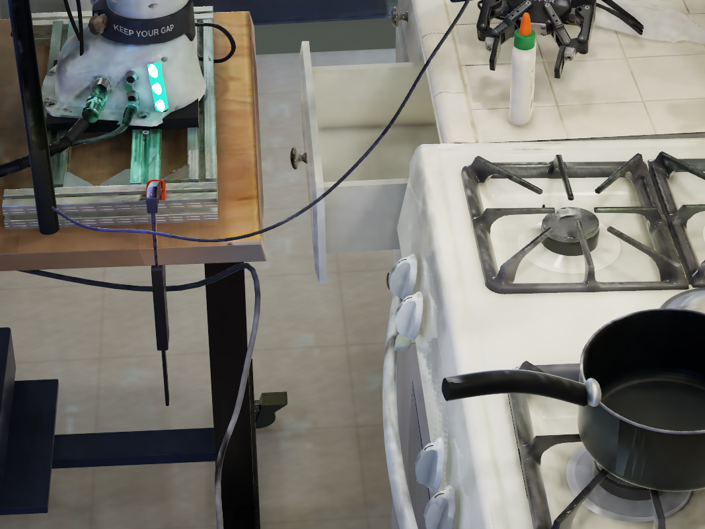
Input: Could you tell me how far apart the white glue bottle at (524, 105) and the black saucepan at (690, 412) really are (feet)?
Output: 2.0 feet
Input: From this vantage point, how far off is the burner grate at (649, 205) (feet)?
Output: 7.3 feet
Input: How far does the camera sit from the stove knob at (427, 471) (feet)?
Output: 6.4 feet
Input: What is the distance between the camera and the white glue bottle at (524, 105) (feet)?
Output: 7.7 feet
